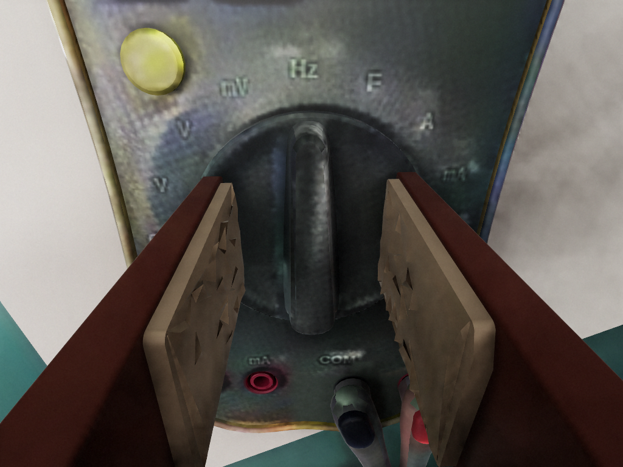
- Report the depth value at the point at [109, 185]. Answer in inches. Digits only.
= 2.9
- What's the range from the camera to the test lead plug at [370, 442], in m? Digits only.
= 0.093
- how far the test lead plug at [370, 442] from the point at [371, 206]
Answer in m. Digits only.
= 0.060
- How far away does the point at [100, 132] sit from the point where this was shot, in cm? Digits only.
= 6.9
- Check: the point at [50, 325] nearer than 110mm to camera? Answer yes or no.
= No.
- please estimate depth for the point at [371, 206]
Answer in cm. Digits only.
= 7.7
